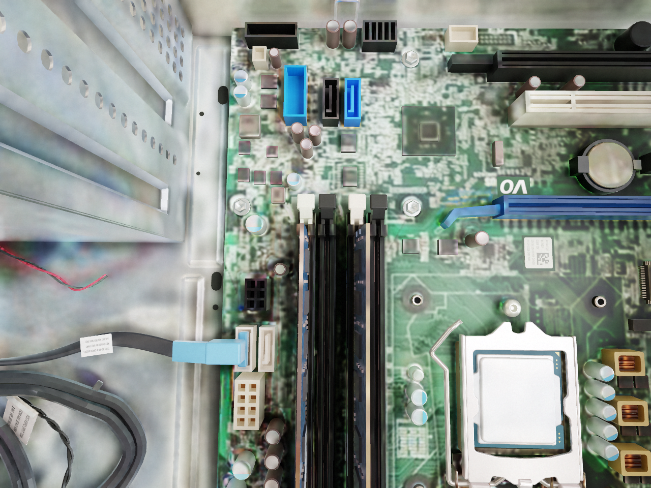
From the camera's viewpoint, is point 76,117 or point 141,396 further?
point 141,396

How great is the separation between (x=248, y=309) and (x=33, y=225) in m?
0.075

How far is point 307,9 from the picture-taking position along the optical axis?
0.165 metres

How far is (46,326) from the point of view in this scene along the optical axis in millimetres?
171

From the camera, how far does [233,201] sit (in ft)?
0.543

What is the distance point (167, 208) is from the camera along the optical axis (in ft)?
0.512

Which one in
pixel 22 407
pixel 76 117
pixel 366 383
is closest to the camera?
pixel 76 117

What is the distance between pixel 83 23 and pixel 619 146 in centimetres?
19.8

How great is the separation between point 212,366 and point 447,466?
103mm

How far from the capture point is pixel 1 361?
5.59 inches

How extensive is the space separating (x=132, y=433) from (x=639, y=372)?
0.203 m

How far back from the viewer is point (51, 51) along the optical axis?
90 mm

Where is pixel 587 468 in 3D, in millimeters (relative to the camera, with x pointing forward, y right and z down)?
(154, 104, 90)

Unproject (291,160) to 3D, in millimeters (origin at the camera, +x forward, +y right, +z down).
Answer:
(167, -15, -36)

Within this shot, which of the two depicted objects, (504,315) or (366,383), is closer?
(366,383)

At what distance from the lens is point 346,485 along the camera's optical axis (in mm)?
151

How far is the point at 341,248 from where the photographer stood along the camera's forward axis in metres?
0.163

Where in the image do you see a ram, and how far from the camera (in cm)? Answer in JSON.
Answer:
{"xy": [364, 357], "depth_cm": 12.8}
